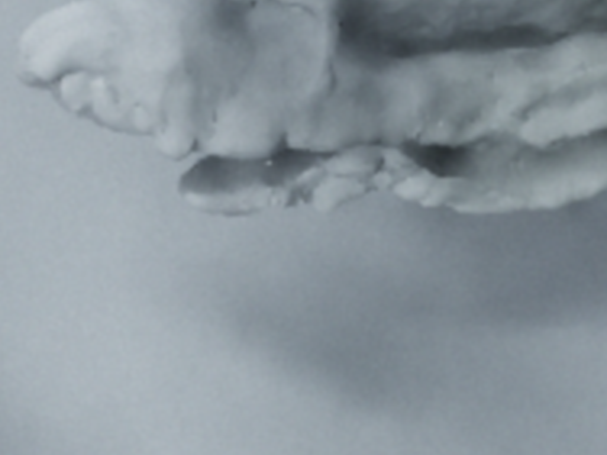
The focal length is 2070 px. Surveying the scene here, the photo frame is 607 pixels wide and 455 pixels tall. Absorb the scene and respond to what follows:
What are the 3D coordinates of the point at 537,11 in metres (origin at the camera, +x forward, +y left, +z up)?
(0.194, -0.022, 0.020)

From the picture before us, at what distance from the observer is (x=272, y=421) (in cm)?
23.3

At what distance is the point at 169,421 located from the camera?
233mm

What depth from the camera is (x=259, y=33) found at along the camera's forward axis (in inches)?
7.17

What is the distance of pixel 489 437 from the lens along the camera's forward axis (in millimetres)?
231

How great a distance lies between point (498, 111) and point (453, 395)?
51mm

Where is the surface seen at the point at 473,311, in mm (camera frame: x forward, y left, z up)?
(239, -19, -10)

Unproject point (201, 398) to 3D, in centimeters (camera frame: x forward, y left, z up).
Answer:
(23.4, 1.2, -1.9)

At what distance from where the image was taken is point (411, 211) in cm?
24.5

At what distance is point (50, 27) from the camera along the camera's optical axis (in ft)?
0.582

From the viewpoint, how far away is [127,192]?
0.810 ft

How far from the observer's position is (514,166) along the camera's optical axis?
199 mm

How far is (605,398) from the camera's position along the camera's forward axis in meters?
0.233
